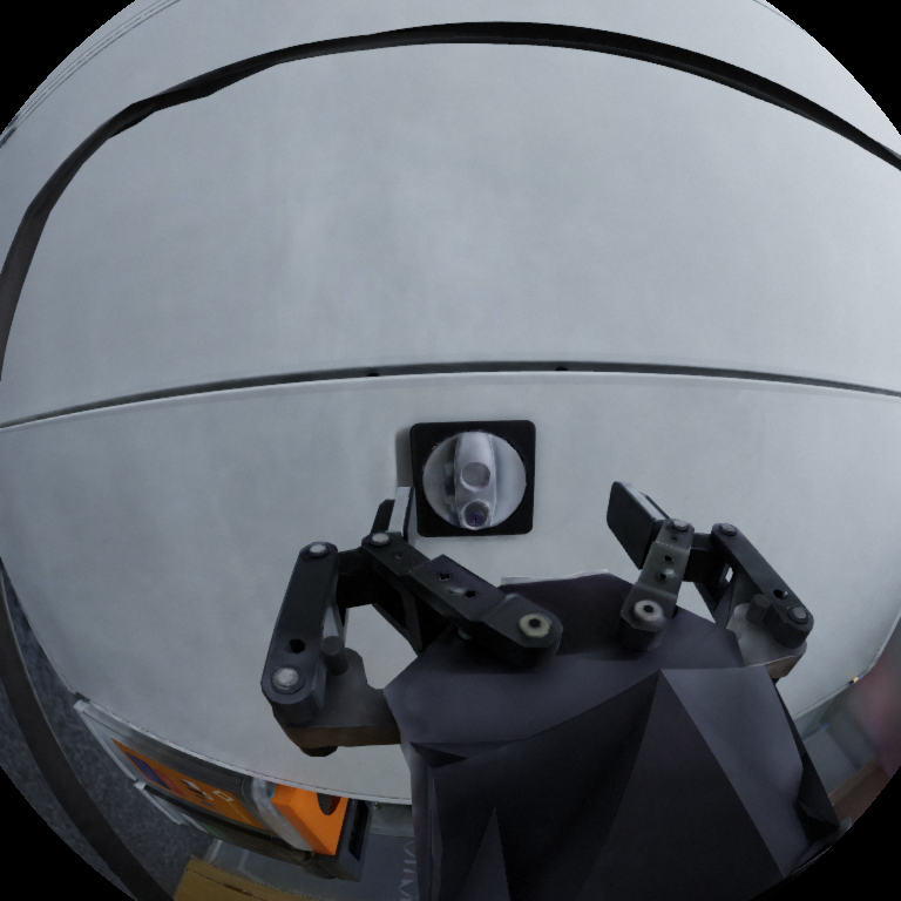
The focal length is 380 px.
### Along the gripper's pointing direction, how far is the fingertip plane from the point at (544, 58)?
158mm.

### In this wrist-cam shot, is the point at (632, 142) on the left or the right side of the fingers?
Right.

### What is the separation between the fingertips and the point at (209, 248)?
319mm.

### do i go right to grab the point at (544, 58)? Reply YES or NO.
YES.

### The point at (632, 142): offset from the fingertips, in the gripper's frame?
Right by 131mm; up by 247mm; forward by 144mm.

